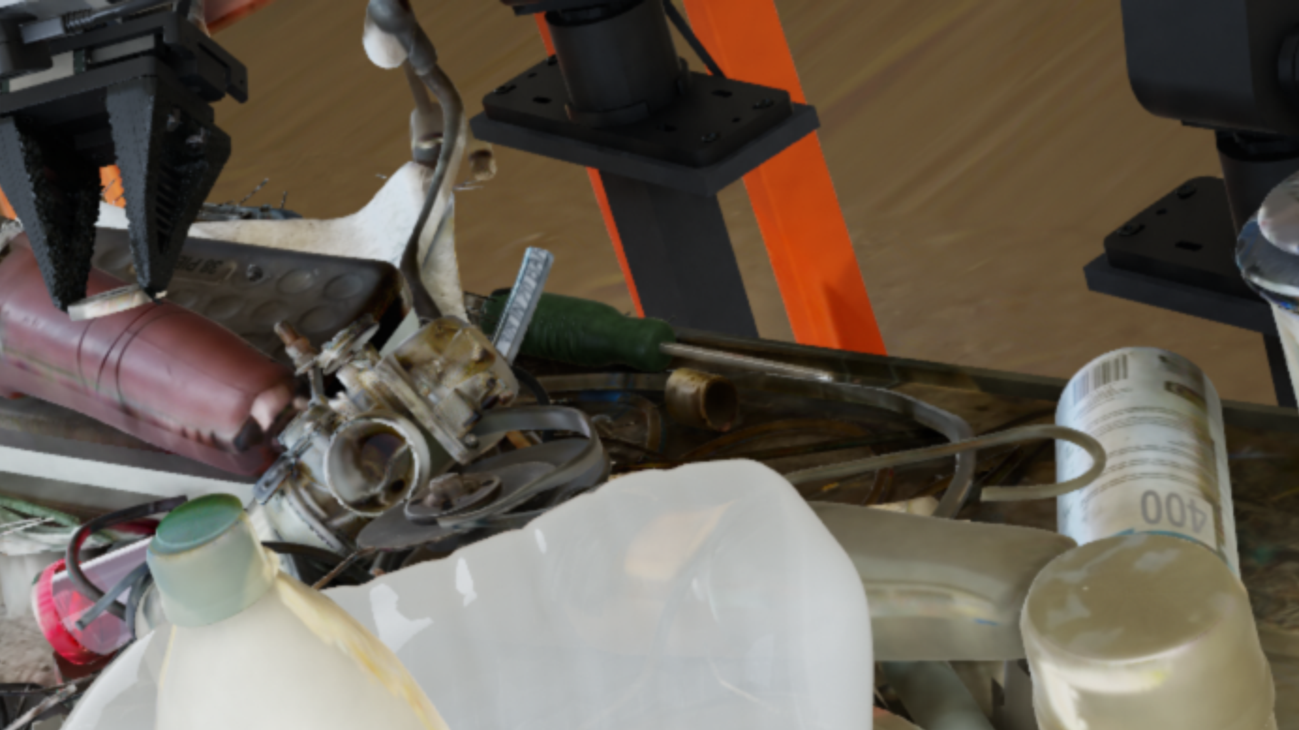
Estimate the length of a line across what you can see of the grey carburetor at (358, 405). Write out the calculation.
Actual span ≈ 11.4 cm
Edge pixels: (255, 484), (469, 322)
Apparent span = √((469 - 255)² + (484 - 322)²) = 268 px
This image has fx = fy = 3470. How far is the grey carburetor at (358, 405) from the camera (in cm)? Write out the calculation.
Distance from the camera = focal length · actual span / apparent span = 3470 · 11.4 / 268 = 147.6 cm
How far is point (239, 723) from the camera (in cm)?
97.1
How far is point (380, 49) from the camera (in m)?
1.682
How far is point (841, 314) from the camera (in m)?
2.544
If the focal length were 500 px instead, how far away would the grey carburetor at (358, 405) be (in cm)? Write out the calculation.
Distance from the camera = focal length · actual span / apparent span = 500 · 11.4 / 268 = 21.3 cm
